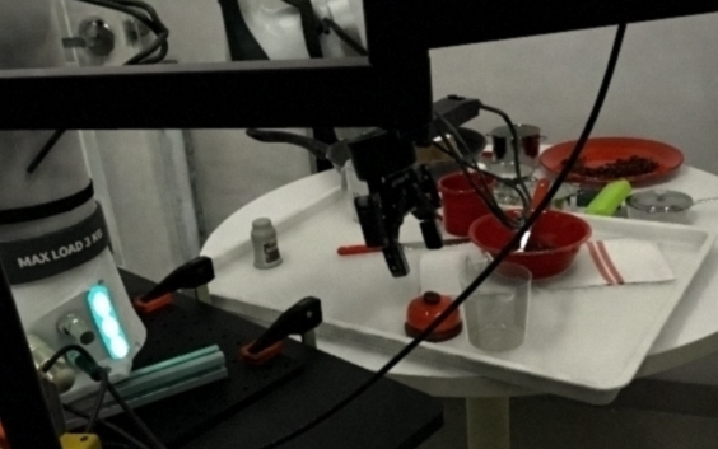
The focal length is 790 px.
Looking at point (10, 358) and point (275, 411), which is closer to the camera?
point (10, 358)

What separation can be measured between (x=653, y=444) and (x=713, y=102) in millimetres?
799

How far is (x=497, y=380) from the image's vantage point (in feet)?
2.81

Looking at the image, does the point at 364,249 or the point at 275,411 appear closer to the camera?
the point at 275,411

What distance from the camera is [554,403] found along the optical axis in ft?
6.57

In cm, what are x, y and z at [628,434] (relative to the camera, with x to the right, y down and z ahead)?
(64.9, 50.7, 185.8)

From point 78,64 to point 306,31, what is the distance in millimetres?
1388

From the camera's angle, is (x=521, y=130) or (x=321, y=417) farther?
(x=521, y=130)

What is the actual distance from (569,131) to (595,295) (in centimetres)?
80.8

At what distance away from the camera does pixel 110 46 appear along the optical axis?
1906mm

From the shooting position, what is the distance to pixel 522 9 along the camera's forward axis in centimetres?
30.7

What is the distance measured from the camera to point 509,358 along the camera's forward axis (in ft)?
2.87

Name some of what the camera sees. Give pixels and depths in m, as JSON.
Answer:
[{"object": "white tray", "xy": [597, 332], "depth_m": 0.909}, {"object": "white napkin", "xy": [638, 269], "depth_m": 1.043}, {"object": "small grey bottle", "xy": [260, 237], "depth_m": 1.156}, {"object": "round metal cookware", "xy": [681, 201], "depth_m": 1.190}]

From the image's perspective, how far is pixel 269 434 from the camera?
690mm

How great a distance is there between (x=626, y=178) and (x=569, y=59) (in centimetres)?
43.0

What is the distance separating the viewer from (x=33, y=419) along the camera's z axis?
0.47m

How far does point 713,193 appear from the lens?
4.258 ft

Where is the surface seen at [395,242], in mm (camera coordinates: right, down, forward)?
(41, 20, 876)
